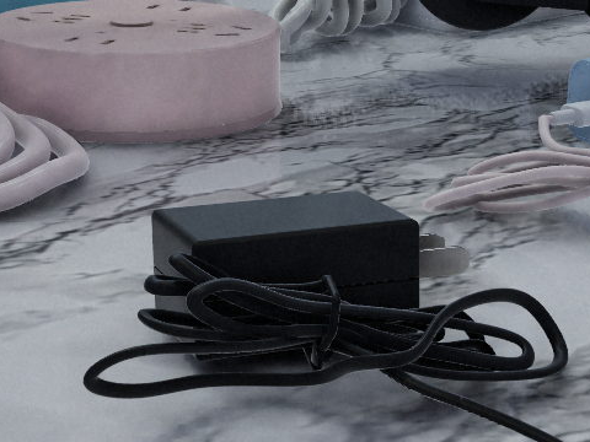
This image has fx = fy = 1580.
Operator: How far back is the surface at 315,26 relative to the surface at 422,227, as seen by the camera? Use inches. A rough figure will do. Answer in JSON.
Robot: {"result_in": 9}
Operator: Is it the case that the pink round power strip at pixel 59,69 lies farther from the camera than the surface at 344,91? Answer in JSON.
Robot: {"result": false}
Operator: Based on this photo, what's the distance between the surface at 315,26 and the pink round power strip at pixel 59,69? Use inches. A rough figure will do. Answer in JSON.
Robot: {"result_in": 7}
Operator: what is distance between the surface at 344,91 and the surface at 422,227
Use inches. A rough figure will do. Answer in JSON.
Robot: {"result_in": 6}
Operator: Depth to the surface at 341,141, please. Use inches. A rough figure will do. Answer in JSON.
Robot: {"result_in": 20}
